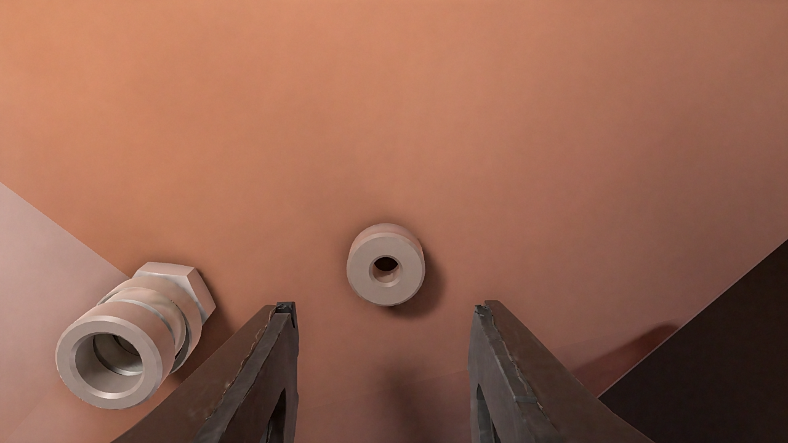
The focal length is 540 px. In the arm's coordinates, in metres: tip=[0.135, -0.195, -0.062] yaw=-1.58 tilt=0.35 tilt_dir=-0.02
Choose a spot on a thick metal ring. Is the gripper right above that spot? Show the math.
Thick metal ring: pixel (376, 290)
Going straight down, the gripper lands at: (385, 267)
Offset right in the picture ≈ -0.002 m
Offset up in the picture ≈ -0.002 m
Picture right, in the arm's axes = (cos(yaw), sin(yaw)) = (cos(-1.58), sin(-1.58)) = (-0.009, -1.000)
Picture up, in the arm's axes = (-sin(yaw), cos(yaw)) = (1.000, -0.009)
Move = offset right × picture right + offset up × picture up = -0.002 × (-0.009, -1.000) + (-0.002) × (1.000, -0.009) = (-0.002, 0.002) m
Target = tip + move = (0.135, -0.195) + (-0.002, 0.002) = (0.133, -0.193) m
Length of the move = √((-0.002)² + 0.002²) = 0.003 m
Lined up (within 0.02 m)? 0.003 < 0.02, so yes
